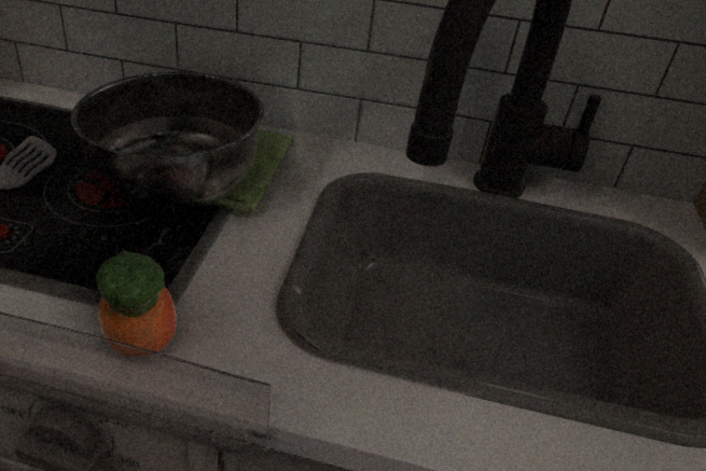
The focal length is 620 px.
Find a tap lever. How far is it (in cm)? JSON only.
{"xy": [579, 148], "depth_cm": 41.3}
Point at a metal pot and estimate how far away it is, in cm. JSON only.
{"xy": [197, 133], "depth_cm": 45.7}
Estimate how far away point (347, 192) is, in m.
0.44
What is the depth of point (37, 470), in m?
0.38
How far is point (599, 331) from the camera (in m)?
0.43
